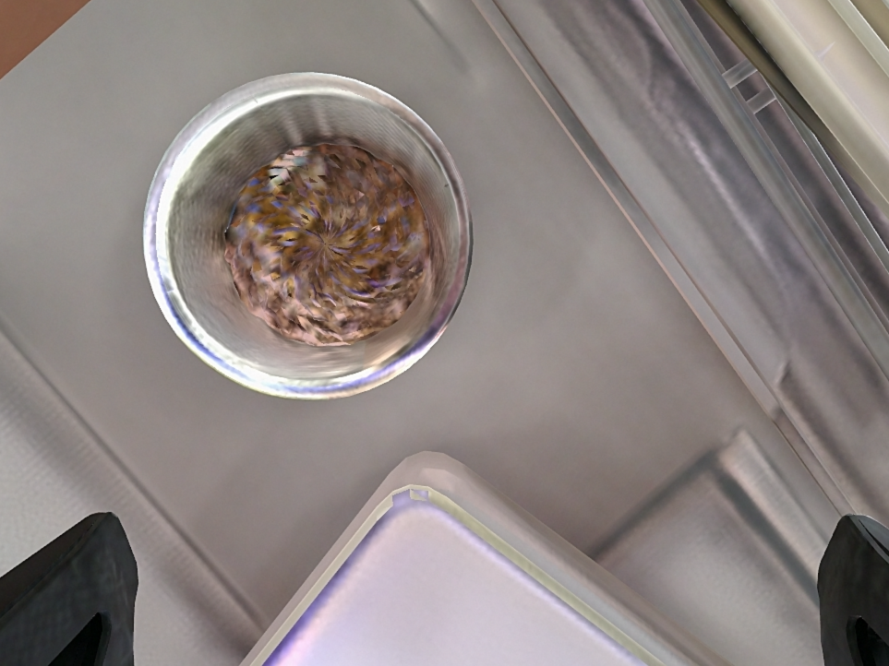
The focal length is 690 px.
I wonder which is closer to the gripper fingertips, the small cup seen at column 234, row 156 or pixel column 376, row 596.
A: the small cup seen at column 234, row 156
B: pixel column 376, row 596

B: pixel column 376, row 596

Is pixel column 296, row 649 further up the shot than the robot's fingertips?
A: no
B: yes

A: no

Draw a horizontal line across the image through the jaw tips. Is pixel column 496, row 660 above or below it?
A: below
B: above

A: below

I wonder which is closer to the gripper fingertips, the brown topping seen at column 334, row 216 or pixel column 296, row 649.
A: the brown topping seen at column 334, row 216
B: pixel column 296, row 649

B: pixel column 296, row 649

